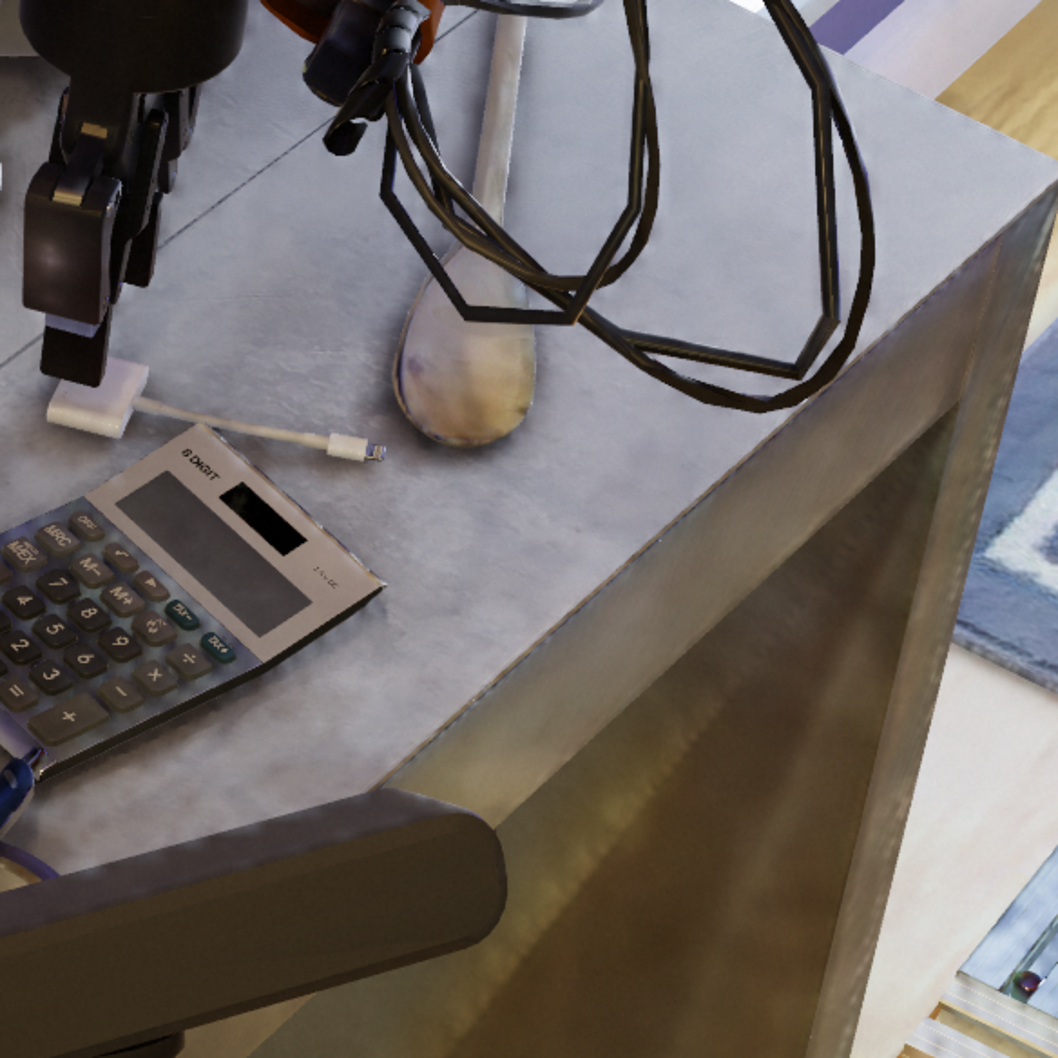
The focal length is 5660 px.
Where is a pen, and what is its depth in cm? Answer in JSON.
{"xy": [11, 787], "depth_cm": 175.9}
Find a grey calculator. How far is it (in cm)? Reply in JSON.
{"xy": [60, 598], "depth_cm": 186.0}
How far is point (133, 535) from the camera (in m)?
1.89
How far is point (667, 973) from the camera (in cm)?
242.5
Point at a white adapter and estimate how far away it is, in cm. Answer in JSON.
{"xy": [115, 388], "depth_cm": 195.7}
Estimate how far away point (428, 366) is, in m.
1.99
